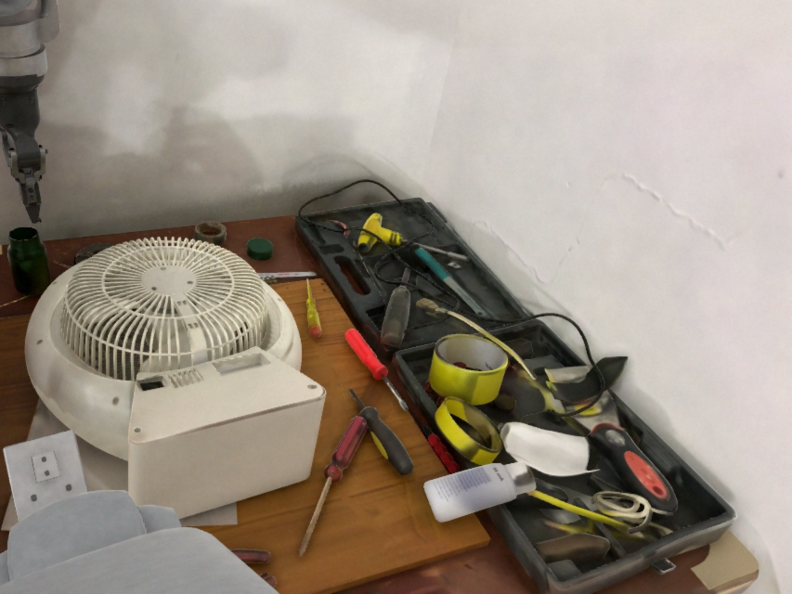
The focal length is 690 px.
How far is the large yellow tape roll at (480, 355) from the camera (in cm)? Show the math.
True size ≈ 8.3 cm
Opposite edges: (432, 360), (503, 377)
Size in pixels = sqrt((503 - 432)^2 + (377 - 360)^2) = 73 px
Distance = focal length * true size / size in pixels = 690 * 8.3 / 73 = 78.5 cm
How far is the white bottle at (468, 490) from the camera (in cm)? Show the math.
True size ≈ 8.4 cm
Opposite edges: (430, 503), (511, 477)
Size in pixels = sqrt((511 - 430)^2 + (503 - 477)^2) = 85 px
Distance = focal length * true size / size in pixels = 690 * 8.4 / 85 = 68.2 cm
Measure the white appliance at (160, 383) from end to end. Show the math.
True size ≈ 26.0 cm
Opposite edges: (66, 425), (296, 324)
Size in pixels = sqrt((296 - 66)^2 + (425 - 324)^2) = 251 px
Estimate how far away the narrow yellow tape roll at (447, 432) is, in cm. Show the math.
True size ≈ 7.8 cm
Opposite edges: (438, 408), (498, 453)
Size in pixels = sqrt((498 - 438)^2 + (453 - 408)^2) = 75 px
Distance = focal length * true size / size in pixels = 690 * 7.8 / 75 = 71.8 cm
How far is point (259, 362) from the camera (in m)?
0.70
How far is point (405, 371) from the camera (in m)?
0.85
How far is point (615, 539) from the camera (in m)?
0.69
